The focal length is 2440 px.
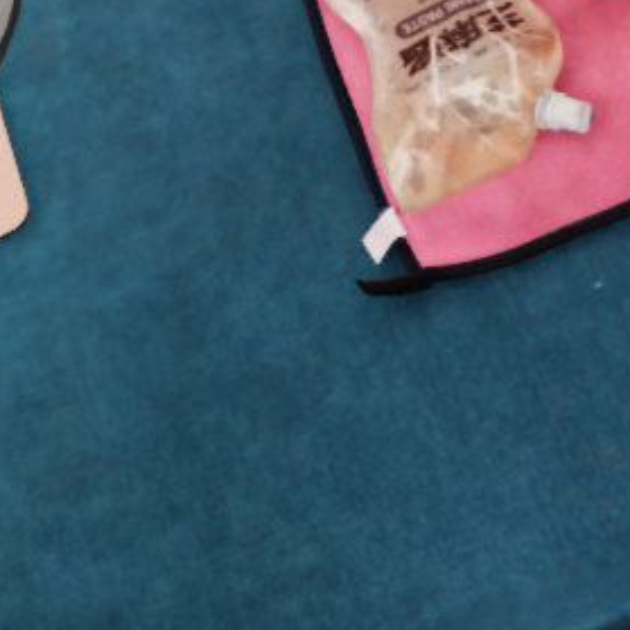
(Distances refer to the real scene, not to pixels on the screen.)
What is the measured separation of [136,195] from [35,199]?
6.1cm

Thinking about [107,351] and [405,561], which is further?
[107,351]

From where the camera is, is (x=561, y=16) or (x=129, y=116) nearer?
(x=561, y=16)

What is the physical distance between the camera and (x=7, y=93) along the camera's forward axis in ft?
4.422

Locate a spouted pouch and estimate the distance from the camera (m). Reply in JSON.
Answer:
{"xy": [484, 50], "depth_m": 1.206}

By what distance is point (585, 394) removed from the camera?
1.134 m

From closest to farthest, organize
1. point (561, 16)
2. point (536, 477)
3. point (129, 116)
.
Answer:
point (536, 477) → point (561, 16) → point (129, 116)

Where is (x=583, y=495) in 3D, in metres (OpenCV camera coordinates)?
(0.123, 0.082, 1.112)

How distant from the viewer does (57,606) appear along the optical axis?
1193 millimetres

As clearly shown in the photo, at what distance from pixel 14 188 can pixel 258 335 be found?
181mm

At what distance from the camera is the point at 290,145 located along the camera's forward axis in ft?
4.135

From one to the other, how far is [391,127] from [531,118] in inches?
2.81

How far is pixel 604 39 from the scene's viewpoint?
1.208m

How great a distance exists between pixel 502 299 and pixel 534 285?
17mm

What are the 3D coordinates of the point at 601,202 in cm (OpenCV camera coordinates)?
(13.8, -5.4, 116.8)

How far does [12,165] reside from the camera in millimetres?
1319

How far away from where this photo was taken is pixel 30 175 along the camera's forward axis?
1.317 meters

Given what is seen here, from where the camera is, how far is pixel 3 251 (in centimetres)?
130.1
